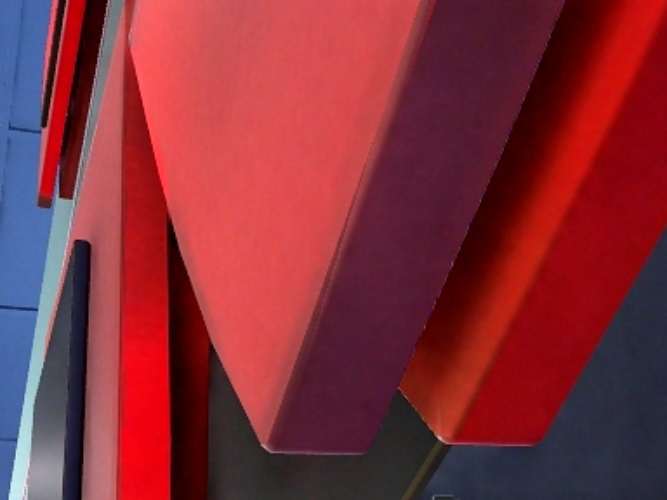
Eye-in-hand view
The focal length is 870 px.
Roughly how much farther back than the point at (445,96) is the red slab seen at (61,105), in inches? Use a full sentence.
The depth gap between the point at (445,96) and the farther red slab seen at (61,105) is 39.8 inches.
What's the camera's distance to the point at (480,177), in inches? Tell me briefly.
The point at (480,177) sits 5.1 inches from the camera.
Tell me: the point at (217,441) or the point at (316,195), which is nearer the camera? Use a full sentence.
Looking at the point at (217,441) and the point at (316,195), the camera sits closer to the point at (316,195).
